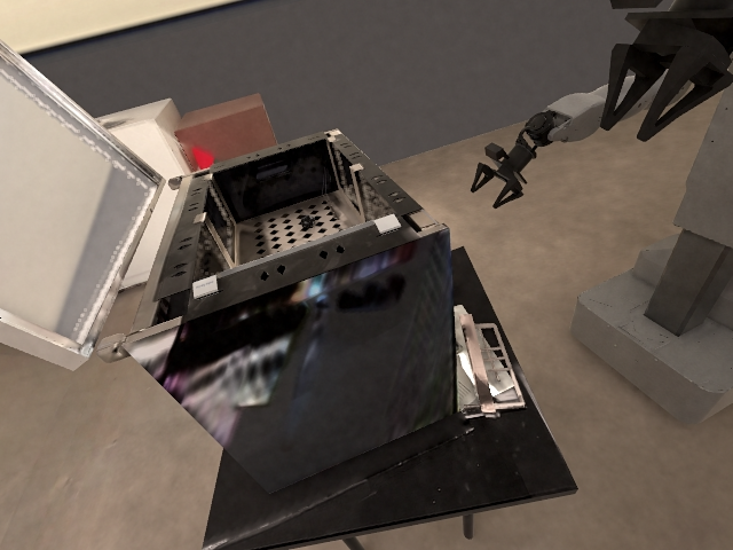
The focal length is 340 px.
Question: How far from the large perforated metal tray seen at (349, 219) is the large metal box seen at (338, 319) (millimeters)? Tell me briefly.
Answer: It comes to 307 mm.

Question: How far from the spot at pixel (38, 109) is the spot at pixel (407, 313) (millimeters)? Tell me briefly.
Answer: It comes to 649 mm.

Question: How far from the spot at pixel (564, 126) is the spot at pixel (654, 110) (millimeters)? Tell me briefly.
Answer: It comes to 590 mm.

Question: How far from the spot at pixel (0, 205) is the spot at pixel (448, 360) (millimeters)? Tell me briefly.
Answer: It comes to 573 mm.

Question: Has the spot at pixel (407, 313) got more than 1000 mm of space between it and the camera? (yes/no)
Answer: no

Question: What distance separates the large perforated metal tray seen at (349, 219) from the camera (millimeters)? Tell me briefly.
Answer: 660 mm, roughly.

Question: distance from camera to the spot at pixel (0, 205) (millimeters)? Tell me briefly.
Answer: 372 mm, roughly.

